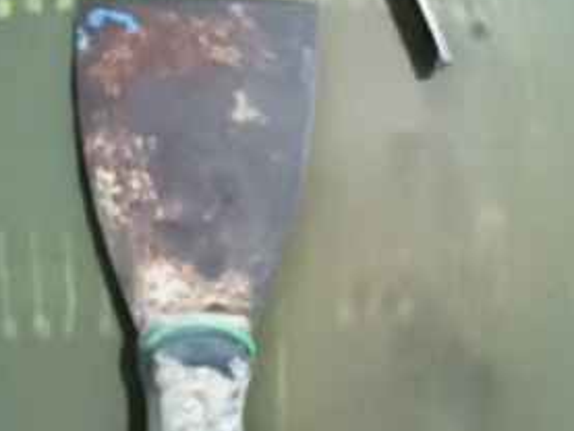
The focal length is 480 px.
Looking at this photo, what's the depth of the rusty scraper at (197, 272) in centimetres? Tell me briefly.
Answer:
12.2 cm, roughly.
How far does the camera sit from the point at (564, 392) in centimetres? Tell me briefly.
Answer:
Looks like 16.5 cm.
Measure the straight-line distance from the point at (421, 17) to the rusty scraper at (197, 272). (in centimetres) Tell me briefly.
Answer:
Estimated: 10.3 cm.
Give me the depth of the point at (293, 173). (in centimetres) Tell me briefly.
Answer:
About 13.0 cm.
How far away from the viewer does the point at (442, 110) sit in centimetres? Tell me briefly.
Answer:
Maybe 14.9 cm.
